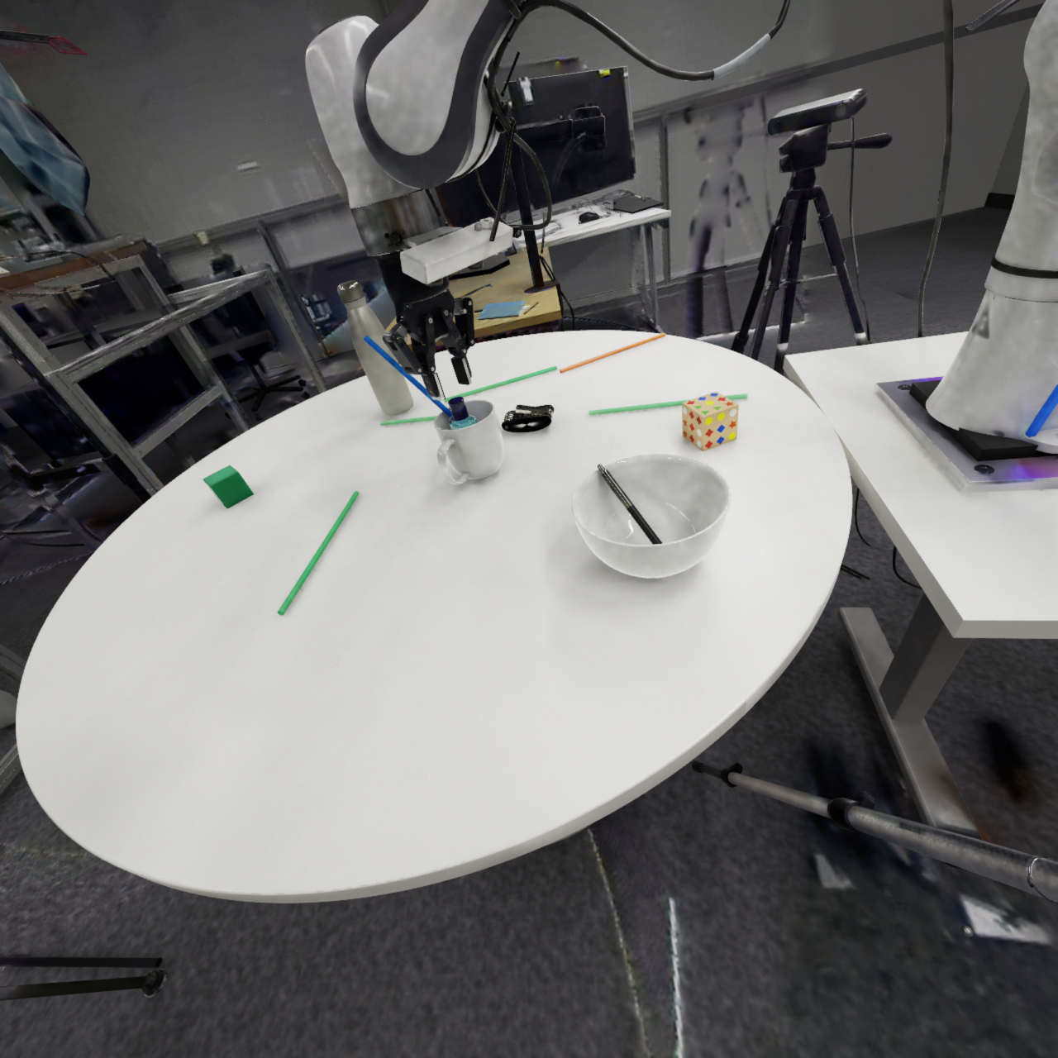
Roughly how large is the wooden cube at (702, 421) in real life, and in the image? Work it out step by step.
Real size ≈ 7.4 cm
Edge pixels: (682, 421), (738, 421)
Apparent size = 738 − 682 = 56 px
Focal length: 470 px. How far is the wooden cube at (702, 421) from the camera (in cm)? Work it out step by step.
Distance = focal length × real size / apparent size = 470 × 7.4 / 56 = 62.1 cm
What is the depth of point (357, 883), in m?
0.333
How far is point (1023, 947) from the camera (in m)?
0.731
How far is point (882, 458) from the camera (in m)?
0.569
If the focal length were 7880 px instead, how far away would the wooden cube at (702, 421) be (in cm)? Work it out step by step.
Distance = focal length × real size / apparent size = 7880 × 7.4 / 56 = 1041.3 cm
